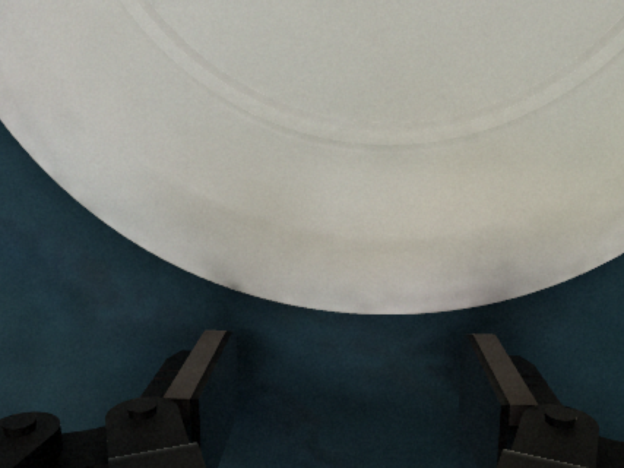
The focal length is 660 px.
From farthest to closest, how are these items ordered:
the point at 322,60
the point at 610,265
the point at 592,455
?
1. the point at 610,265
2. the point at 322,60
3. the point at 592,455

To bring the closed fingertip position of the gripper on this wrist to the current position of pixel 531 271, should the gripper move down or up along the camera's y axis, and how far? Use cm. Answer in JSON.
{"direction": "up", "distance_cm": 2.5}

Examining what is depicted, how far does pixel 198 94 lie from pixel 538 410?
0.283 ft

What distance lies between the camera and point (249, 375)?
0.163 m

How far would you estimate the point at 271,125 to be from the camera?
0.426 ft

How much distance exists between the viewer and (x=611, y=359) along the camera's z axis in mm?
157

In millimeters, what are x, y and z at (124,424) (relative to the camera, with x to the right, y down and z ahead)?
(-31, 31, 108)

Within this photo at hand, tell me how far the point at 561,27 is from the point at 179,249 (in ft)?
0.305

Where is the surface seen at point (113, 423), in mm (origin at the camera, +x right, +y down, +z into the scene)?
(-33, 31, 108)

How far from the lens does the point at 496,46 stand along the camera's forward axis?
125 millimetres

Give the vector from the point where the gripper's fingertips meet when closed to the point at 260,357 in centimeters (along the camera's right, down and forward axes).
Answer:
(-2.1, -0.3, 1.0)

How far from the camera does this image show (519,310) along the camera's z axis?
0.156 metres

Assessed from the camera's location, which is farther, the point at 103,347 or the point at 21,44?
the point at 103,347

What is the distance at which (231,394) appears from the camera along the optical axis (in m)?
0.150

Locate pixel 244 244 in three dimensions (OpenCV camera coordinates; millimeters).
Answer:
(-15, 2, 146)

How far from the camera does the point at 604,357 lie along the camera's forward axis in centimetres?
15.7

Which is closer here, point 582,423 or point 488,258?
point 582,423

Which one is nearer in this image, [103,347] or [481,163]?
[481,163]

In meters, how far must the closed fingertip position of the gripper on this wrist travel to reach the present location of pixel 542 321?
0.048

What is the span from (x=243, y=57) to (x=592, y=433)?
9.1 centimetres

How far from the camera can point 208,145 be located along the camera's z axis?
0.135m

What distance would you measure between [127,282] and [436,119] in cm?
8.3

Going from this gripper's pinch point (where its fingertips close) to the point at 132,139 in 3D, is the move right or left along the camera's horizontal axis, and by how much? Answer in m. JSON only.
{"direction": "left", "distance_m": 0.046}

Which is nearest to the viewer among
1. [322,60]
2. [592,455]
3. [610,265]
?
[592,455]

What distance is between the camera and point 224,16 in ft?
0.414

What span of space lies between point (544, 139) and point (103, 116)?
0.090m

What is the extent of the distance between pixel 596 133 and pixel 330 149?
5.3cm
